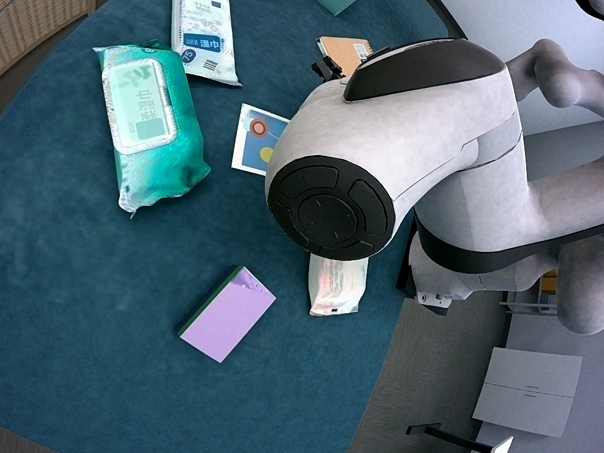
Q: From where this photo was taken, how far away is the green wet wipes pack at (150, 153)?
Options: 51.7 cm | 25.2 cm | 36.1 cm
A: 25.2 cm
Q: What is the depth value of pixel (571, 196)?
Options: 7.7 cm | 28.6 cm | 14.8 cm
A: 14.8 cm
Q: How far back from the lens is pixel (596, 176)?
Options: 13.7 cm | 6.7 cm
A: 13.7 cm
